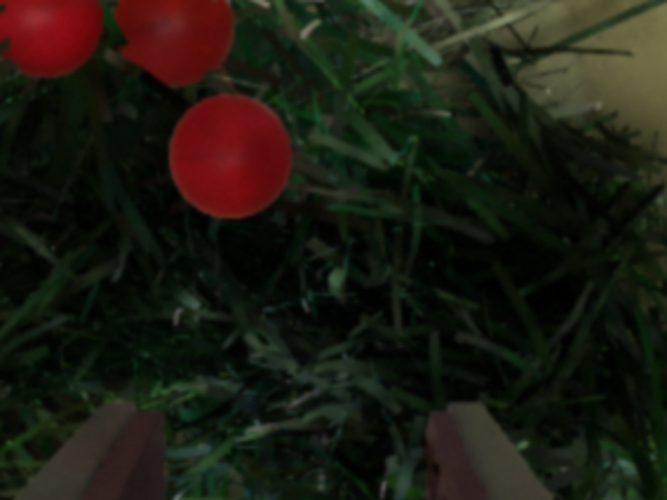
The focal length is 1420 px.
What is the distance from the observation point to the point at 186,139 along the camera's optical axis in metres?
0.165

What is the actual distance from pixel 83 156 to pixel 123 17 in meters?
0.019

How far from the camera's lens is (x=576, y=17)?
9.57 inches

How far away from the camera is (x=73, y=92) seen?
0.590 feet

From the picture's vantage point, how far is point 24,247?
0.209 meters

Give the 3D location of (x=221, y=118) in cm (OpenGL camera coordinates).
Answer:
(-1.3, 1.5, -16.4)

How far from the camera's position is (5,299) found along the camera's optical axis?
0.179m

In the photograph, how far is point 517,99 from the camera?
20.6 cm

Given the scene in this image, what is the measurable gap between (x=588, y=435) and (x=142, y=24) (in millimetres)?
80

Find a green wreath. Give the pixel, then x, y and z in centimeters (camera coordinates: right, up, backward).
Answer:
(120, 134), at (-3.1, 1.7, -21.2)

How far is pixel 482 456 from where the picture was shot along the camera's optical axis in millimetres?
121

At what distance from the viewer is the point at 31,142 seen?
19.0 centimetres

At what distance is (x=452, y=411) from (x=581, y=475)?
0.040 meters

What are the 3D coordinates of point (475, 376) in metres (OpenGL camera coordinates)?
(0.019, -0.017, -0.186)
